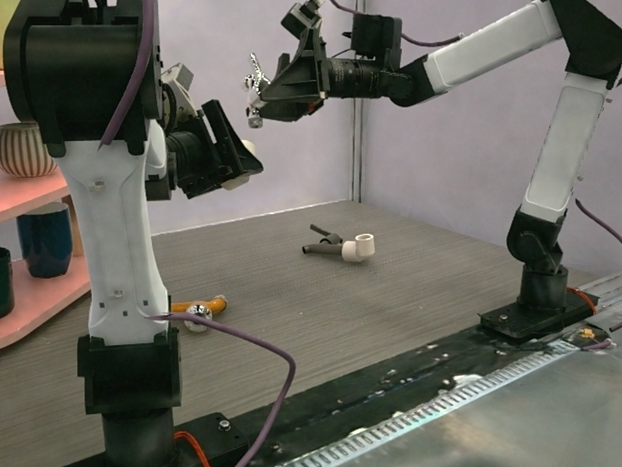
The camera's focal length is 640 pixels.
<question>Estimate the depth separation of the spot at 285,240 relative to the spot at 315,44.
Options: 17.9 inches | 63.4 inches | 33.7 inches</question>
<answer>17.9 inches</answer>
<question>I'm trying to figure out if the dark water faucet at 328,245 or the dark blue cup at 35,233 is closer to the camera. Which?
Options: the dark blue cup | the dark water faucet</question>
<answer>the dark blue cup</answer>
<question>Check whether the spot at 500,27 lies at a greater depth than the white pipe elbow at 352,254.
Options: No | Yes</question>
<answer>No</answer>
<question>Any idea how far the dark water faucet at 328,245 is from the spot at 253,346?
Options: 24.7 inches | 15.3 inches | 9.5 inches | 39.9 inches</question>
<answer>15.3 inches</answer>
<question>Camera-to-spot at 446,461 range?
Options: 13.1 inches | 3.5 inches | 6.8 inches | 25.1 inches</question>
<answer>25.1 inches</answer>
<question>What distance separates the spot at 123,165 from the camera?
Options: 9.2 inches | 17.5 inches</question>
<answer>17.5 inches</answer>
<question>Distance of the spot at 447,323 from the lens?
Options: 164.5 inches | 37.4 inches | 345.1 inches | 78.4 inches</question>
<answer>37.4 inches</answer>
